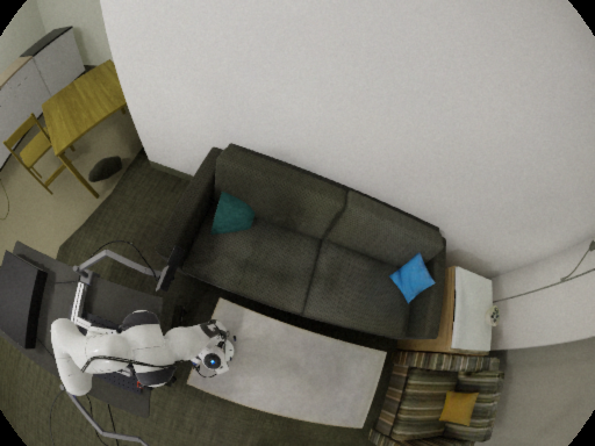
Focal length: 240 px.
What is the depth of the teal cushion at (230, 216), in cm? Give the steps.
Actual size ≈ 23.3 cm
Edges: (215, 212), (252, 223)
Size in pixels = √((252 − 215)² + (223 − 212)²) = 39 px
Distance from the camera = focal length × actual size ÷ size in pixels = 240 × 23.3 ÷ 39 = 143.4 cm
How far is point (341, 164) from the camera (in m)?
1.323
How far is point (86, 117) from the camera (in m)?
1.197
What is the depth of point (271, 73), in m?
0.920
